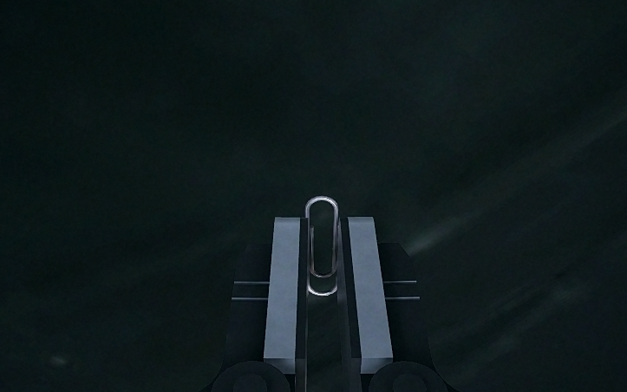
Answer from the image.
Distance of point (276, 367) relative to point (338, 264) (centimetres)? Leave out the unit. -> 3.6
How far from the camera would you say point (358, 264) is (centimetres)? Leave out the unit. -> 12.6
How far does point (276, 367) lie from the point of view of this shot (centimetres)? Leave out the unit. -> 11.1
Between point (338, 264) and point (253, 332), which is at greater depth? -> point (338, 264)
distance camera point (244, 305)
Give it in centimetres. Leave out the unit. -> 12.3
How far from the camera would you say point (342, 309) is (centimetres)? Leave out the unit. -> 13.0
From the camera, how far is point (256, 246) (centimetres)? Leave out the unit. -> 13.5
